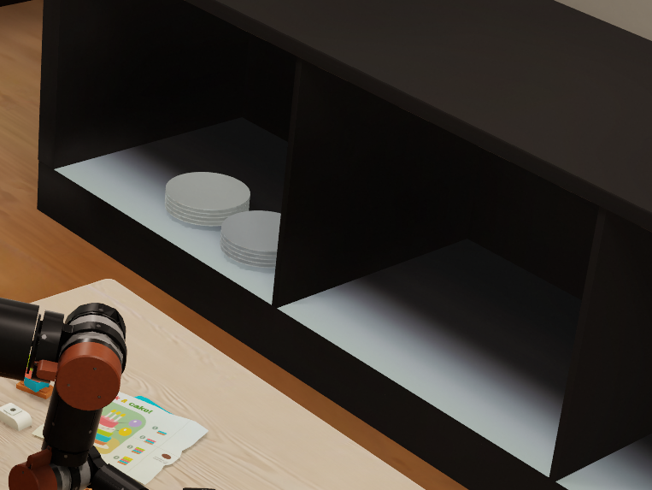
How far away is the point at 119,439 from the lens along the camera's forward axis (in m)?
3.286

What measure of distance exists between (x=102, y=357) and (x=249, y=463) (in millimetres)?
739

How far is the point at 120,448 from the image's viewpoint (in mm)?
3264

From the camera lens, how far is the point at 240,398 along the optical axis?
3453mm

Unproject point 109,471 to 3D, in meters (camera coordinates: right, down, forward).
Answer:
(-0.317, 0.332, 2.818)

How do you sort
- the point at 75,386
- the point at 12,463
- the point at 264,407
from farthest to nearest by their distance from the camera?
the point at 264,407 > the point at 12,463 > the point at 75,386

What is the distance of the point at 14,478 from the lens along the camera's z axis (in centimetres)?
278.0

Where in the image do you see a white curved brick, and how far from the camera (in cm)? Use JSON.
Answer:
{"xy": [20, 417], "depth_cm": 328.9}

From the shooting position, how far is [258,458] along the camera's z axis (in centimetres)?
328.7

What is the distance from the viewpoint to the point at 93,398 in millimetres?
2609

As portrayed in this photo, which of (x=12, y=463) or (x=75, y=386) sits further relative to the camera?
(x=12, y=463)

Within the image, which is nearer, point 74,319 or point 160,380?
point 74,319

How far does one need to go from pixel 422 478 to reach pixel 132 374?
4.285 feet

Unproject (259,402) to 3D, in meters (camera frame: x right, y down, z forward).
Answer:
(-0.119, 0.281, 3.447)

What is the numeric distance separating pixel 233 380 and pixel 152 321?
251mm

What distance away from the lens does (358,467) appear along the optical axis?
3295mm

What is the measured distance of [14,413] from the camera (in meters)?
3.292

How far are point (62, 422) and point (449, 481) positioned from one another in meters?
2.010
